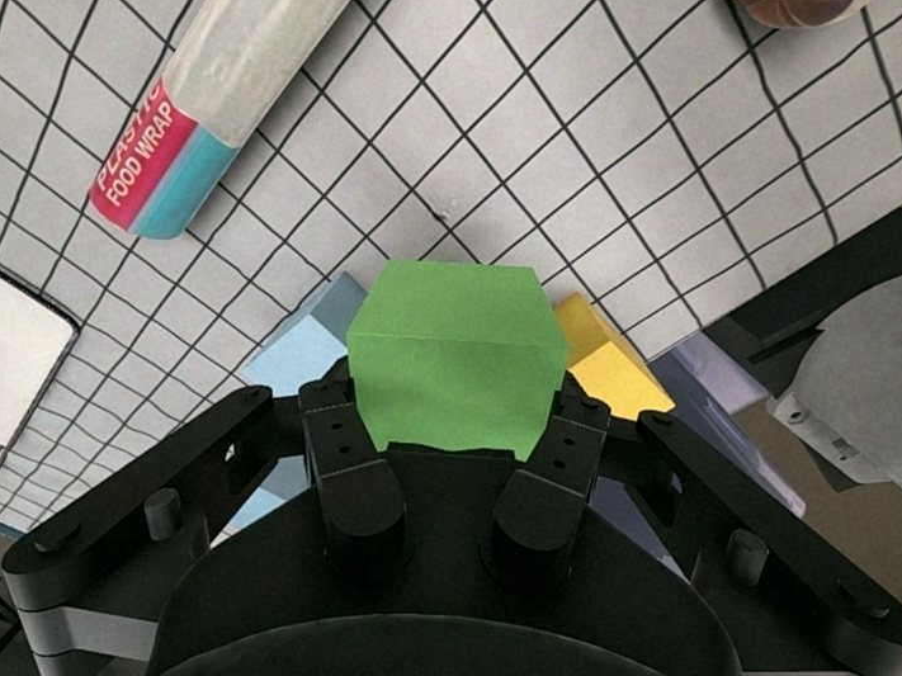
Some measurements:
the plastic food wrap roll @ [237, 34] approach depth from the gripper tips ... 0.049 m
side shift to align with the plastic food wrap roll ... left: 0.103 m
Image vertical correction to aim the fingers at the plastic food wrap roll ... up
